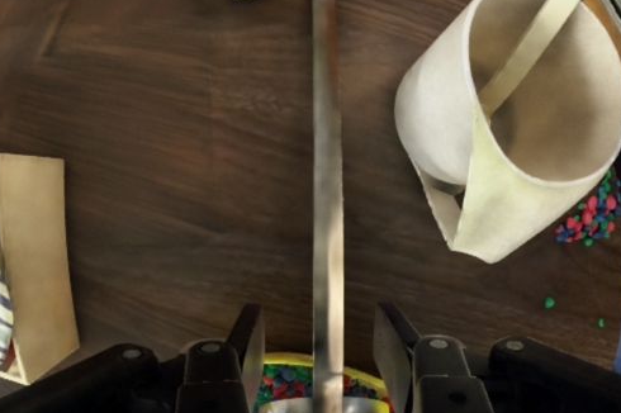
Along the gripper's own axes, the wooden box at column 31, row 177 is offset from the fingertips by 16 centimetres left, 6 centimetres up and 5 centimetres forward.
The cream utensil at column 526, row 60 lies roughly 14 centimetres from the fingertips.
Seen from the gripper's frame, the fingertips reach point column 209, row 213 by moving 6 centimetres left, 3 centimetres up and 8 centimetres forward.
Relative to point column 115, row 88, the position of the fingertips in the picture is lower.
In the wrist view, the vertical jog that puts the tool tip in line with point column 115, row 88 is 11 centimetres up.
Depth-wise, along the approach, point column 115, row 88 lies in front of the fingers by 9 centimetres.
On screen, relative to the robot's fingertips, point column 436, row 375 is lower.
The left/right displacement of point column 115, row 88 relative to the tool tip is 13 centimetres left.
